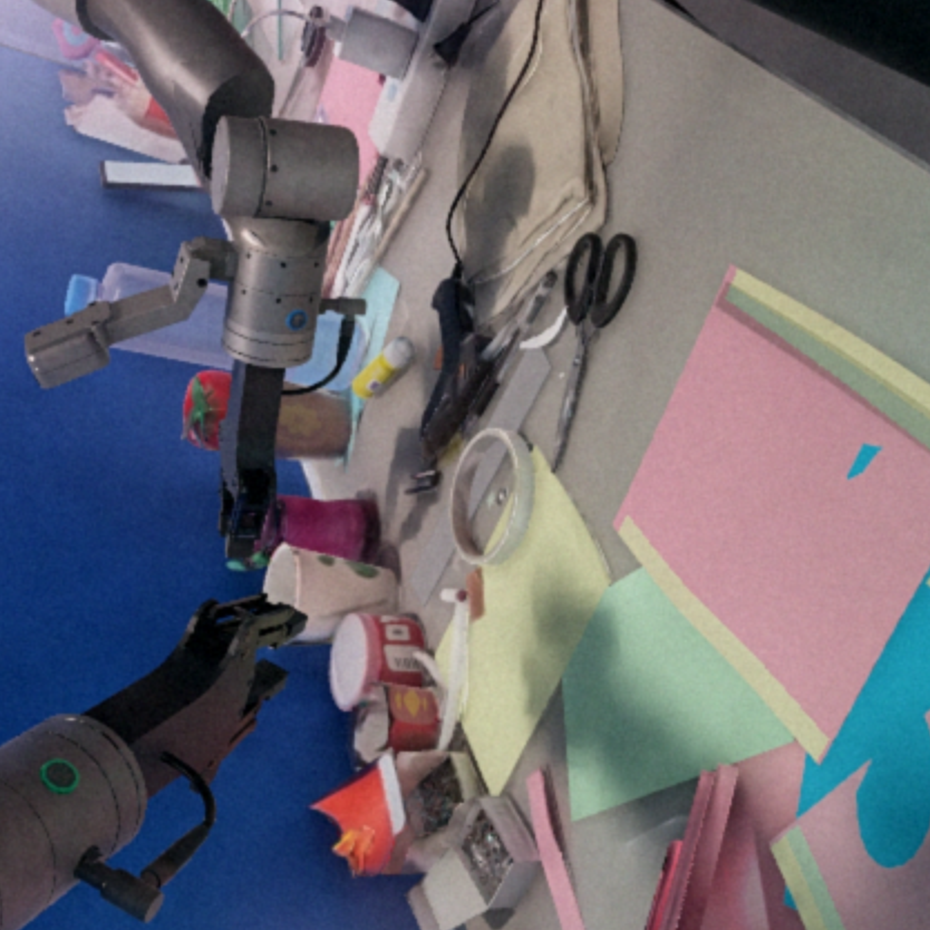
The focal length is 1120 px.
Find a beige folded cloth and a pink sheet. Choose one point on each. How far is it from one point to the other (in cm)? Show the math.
Beige folded cloth: pixel (574, 146), depth: about 69.4 cm
Pink sheet: pixel (857, 549), depth: about 45.7 cm
Offset across the image: about 24.9 cm
Depth offset = 69.4 - 45.7 = 23.7 cm
Distance = sqrt(offset across the image^2 + depth offset^2) = sqrt(24.9^2 + 23.7^2) = 34.4 cm
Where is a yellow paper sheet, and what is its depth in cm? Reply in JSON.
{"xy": [529, 598], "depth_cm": 66.6}
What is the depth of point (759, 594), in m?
0.501
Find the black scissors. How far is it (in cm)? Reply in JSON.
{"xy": [598, 320], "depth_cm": 64.5}
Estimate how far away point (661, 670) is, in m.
0.552
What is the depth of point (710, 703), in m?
0.518
